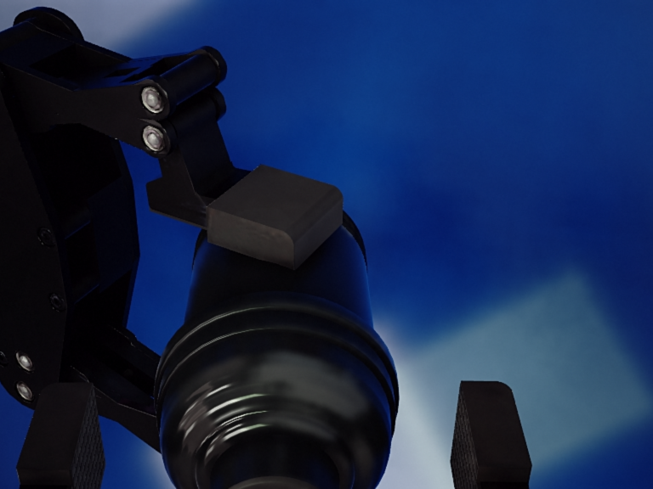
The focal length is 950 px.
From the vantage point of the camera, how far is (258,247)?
16.4 cm

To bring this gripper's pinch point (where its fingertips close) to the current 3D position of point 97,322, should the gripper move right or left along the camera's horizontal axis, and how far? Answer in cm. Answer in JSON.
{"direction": "left", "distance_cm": 4.7}

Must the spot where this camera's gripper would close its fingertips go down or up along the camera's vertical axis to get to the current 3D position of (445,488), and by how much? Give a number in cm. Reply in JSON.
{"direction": "down", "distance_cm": 4.2}

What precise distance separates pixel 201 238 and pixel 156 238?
12.0 centimetres

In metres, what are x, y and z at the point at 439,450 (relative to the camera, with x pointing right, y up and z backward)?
(0.034, -0.062, -0.285)

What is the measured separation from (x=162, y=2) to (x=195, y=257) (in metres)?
0.141

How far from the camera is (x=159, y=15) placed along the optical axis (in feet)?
0.987

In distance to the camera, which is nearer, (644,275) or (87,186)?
(87,186)

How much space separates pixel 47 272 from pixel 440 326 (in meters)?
0.130

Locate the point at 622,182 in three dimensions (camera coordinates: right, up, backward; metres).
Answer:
(0.083, 0.018, -0.269)

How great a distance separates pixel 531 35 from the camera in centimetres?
27.3

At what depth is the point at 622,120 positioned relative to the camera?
26.8 cm

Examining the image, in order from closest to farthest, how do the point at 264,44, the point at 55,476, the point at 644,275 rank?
the point at 55,476 → the point at 644,275 → the point at 264,44

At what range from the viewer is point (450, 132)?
0.918 feet

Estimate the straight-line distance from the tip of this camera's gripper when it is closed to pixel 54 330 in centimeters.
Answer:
7.4

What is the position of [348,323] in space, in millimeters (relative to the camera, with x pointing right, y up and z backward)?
(3, -13, -151)

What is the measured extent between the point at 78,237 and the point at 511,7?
0.145m

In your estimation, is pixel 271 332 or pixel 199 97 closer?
pixel 271 332

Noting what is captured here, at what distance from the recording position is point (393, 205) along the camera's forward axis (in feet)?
0.934

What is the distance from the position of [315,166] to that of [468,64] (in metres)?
0.055

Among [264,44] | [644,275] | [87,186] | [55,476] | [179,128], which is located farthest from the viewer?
[264,44]

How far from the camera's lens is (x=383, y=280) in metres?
0.287

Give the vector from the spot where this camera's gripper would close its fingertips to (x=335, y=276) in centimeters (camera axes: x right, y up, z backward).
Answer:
(0.9, 2.5, -1.8)

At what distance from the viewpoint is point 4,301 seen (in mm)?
205

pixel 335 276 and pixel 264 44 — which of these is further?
pixel 264 44

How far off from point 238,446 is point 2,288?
0.289 feet

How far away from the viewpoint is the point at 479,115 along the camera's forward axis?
0.277 metres
